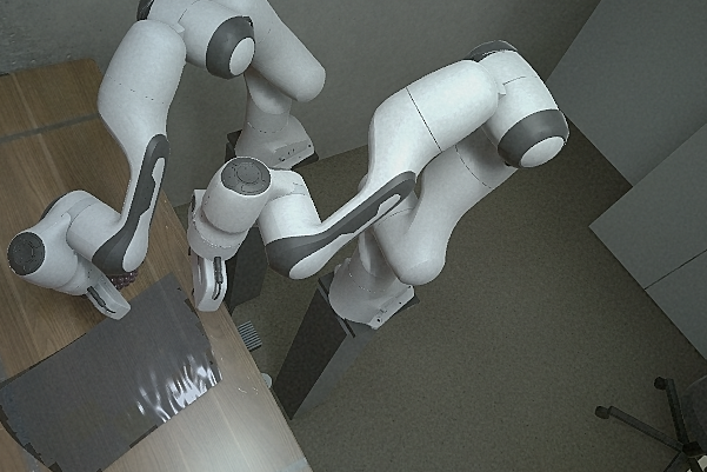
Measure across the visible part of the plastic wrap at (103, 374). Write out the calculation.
Actual span ~ 26.0 cm
Edges: (79, 336), (143, 437)
Apparent span = sqrt((143 - 79)**2 + (437 - 336)**2) = 120 px
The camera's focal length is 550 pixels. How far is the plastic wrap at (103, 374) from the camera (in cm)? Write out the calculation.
Distance from the camera = focal length * actual span / apparent span = 550 * 26.0 / 120 = 119.2 cm
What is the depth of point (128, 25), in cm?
158.6
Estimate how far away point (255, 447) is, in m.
1.15
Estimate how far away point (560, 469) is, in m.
2.17
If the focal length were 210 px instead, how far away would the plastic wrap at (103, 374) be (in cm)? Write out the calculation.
Distance from the camera = focal length * actual span / apparent span = 210 * 26.0 / 120 = 45.5 cm
